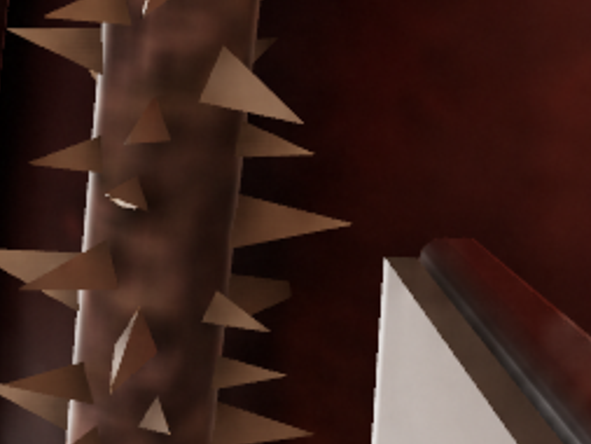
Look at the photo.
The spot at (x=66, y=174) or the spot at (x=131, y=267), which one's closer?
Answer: The spot at (x=131, y=267)
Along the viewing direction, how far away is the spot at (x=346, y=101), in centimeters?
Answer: 11.4 cm
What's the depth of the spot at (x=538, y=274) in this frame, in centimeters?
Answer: 10.5 cm
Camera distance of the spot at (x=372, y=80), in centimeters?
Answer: 11.2 cm
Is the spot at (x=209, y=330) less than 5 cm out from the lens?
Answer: No
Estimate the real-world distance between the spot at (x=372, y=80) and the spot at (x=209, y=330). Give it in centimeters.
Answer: 2.4 cm
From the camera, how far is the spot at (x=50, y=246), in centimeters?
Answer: 14.0 cm
